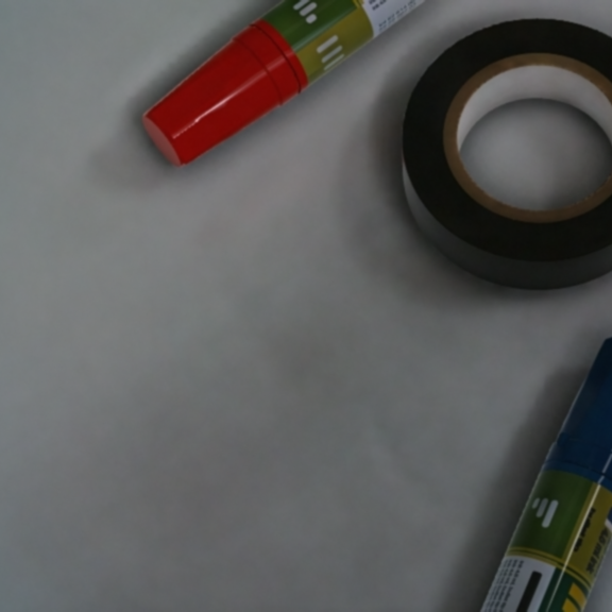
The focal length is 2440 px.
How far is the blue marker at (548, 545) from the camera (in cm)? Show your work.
Actual size ≈ 1.9 cm
Edge pixels: (514, 531), (600, 567)
Apparent size = √((600 - 514)² + (567 - 531)²) = 93 px
Distance = focal length · actual size / apparent size = 2440 · 1.9 / 93 = 49.8 cm
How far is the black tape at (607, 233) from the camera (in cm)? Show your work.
Actual size ≈ 6.4 cm
Edge pixels: (539, 18), (539, 290)
Apparent size = 290 - 18 = 272 px
Distance = focal length · actual size / apparent size = 2440 · 6.4 / 272 = 57.4 cm
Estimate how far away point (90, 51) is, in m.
0.579
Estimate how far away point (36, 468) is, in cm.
53.6
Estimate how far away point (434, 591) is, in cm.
52.2
